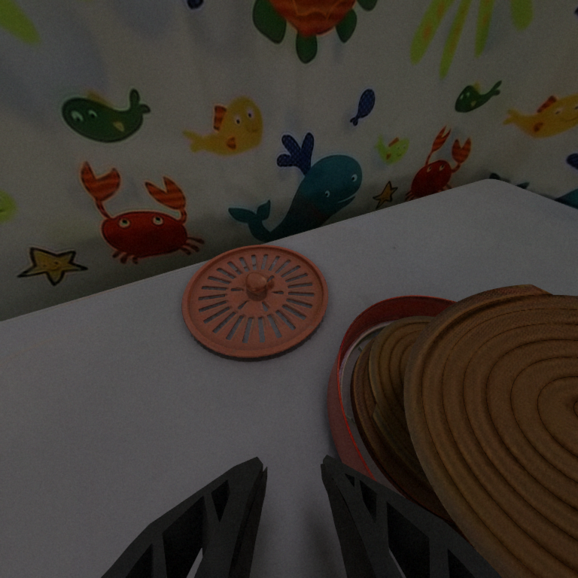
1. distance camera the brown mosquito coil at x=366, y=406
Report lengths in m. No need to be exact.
0.14 m or so.
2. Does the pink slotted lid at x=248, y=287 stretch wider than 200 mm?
no
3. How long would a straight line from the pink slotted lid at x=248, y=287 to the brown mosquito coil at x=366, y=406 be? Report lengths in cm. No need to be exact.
Approximately 15 cm.
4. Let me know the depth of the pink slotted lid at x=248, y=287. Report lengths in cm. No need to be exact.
23 cm, roughly.
